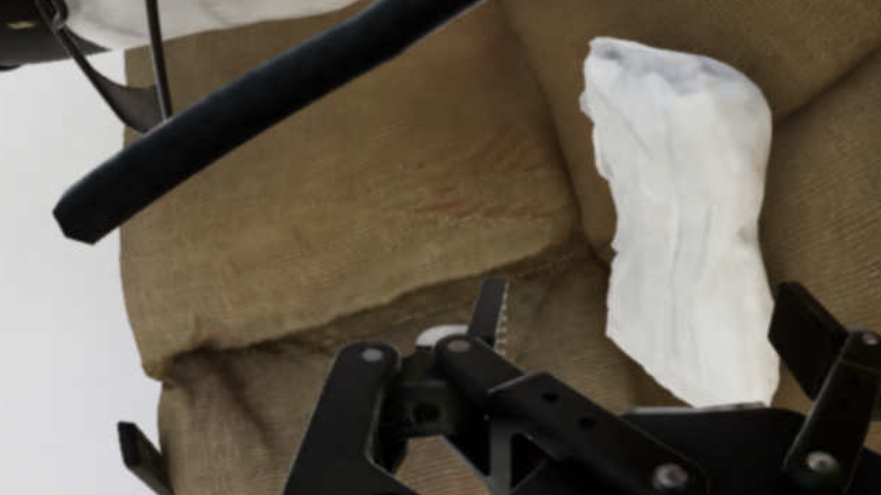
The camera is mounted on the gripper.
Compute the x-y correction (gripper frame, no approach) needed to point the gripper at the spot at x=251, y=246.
0.252 meters left, 0.057 meters down
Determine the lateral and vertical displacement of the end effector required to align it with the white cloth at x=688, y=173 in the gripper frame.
0.032 meters right, 0.025 meters up
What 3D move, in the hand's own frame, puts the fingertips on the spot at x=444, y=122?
0.112 meters left, 0.023 meters up, 0.250 meters forward
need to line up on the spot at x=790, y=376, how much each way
0.105 meters right, 0.085 meters down
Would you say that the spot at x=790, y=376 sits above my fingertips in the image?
no
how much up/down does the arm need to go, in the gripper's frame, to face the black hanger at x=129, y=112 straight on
0.056 meters up
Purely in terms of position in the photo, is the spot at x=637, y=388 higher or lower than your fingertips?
lower
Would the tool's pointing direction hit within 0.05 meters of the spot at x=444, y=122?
no
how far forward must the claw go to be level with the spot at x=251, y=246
0.172 meters
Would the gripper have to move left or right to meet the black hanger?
left
